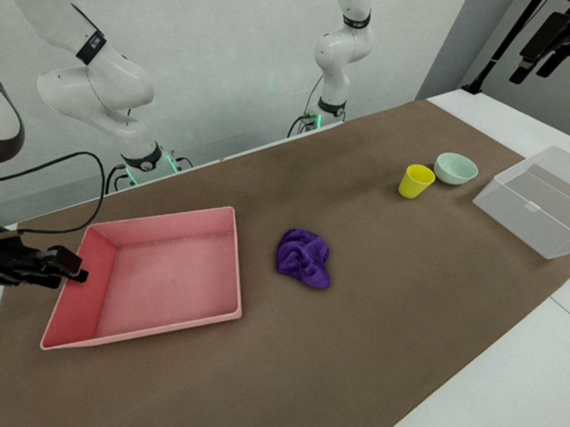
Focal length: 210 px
Q: The yellow cup at [409, 188] — how wide is it in reality?
A: It measures about 69 millimeters.
Q: What is the distance between the camera and the purple cloth at [306, 247]?
A: Looks like 498 millimeters.
Q: Tell me if the purple cloth at [306, 247] is wider than 50 millimeters. True or false?
A: true
Q: The yellow cup at [409, 188] — depth?
A: It's about 635 millimeters away.
Q: Which one is closer up, the light green bowl at [455, 167] or the pink box at [119, 261]?
A: The pink box, by the look of it.
Q: How much is the distance from the pink box at [119, 261] to the purple cloth at [306, 247]?
A: approx 460 millimeters
